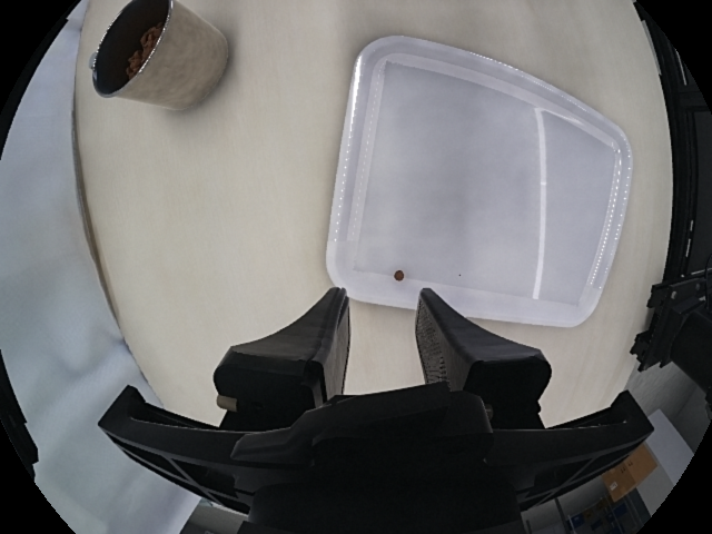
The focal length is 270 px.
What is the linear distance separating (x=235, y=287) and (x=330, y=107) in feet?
0.536

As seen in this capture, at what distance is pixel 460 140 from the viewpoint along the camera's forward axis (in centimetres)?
16.1

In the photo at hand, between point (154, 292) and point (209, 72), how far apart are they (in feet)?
0.710

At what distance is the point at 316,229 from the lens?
7.59 inches

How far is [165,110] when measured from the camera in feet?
0.538

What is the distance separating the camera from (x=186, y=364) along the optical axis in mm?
253

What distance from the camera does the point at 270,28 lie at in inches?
5.53

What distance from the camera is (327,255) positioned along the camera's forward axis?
0.185 m

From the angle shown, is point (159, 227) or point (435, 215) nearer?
point (435, 215)

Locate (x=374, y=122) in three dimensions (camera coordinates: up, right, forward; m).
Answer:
(0.097, 0.012, 0.162)

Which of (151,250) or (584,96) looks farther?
(151,250)

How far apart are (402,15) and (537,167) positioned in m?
0.155

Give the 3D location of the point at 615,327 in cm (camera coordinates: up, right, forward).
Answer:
(-7.2, 30.9, 20.4)

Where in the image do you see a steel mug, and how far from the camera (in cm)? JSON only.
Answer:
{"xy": [162, 82], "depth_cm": 11.1}

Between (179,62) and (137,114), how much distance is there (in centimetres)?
11.3

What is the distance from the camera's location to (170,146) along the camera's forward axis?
0.175 meters

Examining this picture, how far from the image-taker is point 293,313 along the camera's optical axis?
0.217 meters

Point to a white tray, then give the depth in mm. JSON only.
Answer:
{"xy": [525, 185], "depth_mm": 166}
